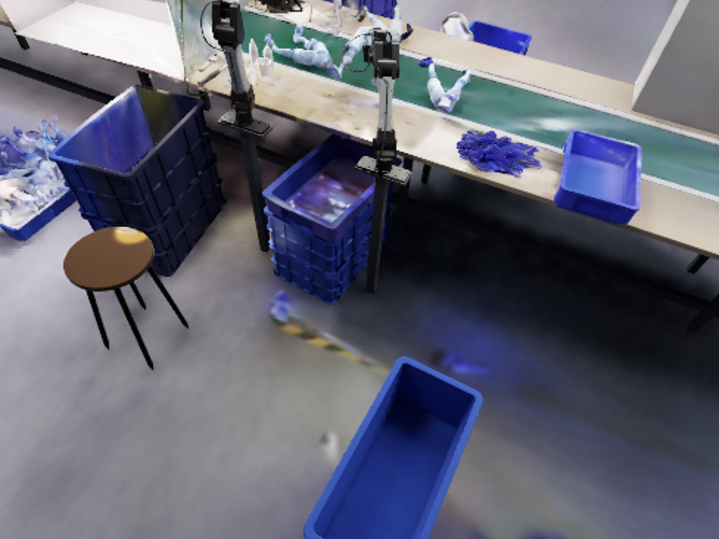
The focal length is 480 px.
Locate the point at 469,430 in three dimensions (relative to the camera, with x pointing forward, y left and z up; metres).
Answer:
(1.241, -0.289, -0.424)

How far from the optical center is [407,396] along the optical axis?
1.50 metres

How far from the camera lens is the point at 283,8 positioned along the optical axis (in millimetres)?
1926

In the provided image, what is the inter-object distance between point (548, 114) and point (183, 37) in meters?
1.66

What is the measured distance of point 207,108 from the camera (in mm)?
3386

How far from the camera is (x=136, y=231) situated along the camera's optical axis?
1892mm

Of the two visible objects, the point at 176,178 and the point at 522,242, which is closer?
the point at 176,178

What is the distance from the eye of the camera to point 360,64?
241.8 cm

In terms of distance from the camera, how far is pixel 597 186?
1869mm

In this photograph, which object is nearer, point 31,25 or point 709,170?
point 709,170

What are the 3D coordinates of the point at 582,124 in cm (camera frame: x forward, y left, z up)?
(217.4, -103.2, 66.8)

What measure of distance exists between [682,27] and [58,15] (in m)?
2.95

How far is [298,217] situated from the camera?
2.05 m

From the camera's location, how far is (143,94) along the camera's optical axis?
2.39m

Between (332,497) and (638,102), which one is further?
(638,102)

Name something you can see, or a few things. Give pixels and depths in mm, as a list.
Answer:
- crates (299, 274): 2340 mm
- round stool (106, 267): 1776 mm
- blue crate (367, 511): 1311 mm

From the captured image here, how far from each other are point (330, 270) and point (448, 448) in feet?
3.29

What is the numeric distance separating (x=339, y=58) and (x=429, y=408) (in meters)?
1.81
